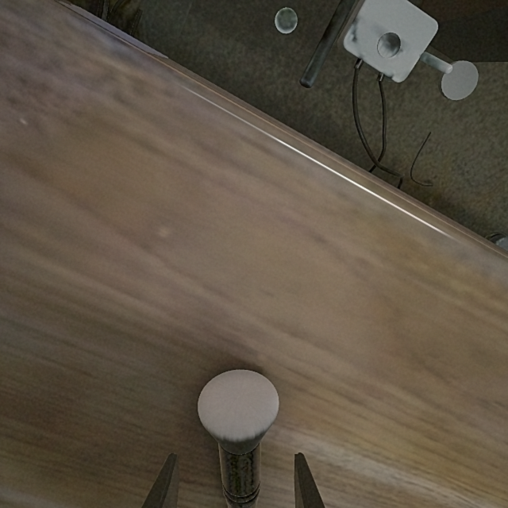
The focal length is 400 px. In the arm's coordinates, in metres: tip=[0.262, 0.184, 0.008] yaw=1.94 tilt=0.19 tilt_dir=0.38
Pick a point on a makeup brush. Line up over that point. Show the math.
Makeup brush: pixel (244, 419)
Going straight down, the gripper lands at: (237, 446)
Offset right in the picture ≈ 0.002 m
Offset up in the picture ≈ 0.012 m
Picture right, in the arm's axes = (cos(yaw), sin(yaw)) = (cos(1.94), sin(1.94)) = (-0.361, 0.933)
Picture up, in the arm's axes = (-sin(yaw), cos(yaw)) = (-0.933, -0.361)
Move = offset right × picture right + offset up × picture up = 0.002 × (-0.361, 0.933) + 0.012 × (-0.933, -0.361) = (-0.012, -0.002) m
New position = tip + move = (0.262, 0.184) + (-0.012, -0.002) = (0.250, 0.182) m
Distance to move = √((-0.012)² + (-0.002)²) = 0.012 m
Lined up to begin with (within 0.02 m)? 0.012 < 0.02, so yes
